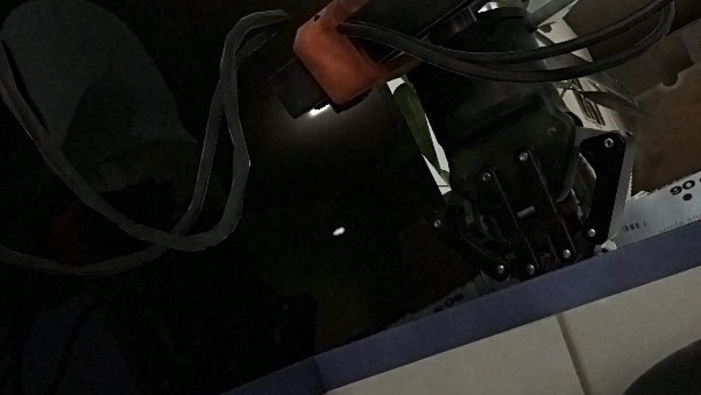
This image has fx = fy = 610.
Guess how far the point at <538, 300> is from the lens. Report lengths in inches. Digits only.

9.3

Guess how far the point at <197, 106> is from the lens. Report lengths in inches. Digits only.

14.2

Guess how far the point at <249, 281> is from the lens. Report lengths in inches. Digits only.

12.7

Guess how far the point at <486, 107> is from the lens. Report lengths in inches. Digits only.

12.2

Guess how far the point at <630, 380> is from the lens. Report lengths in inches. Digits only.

8.6

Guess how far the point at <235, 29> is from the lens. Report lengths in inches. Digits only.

9.9

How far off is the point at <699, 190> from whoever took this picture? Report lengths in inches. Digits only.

26.1

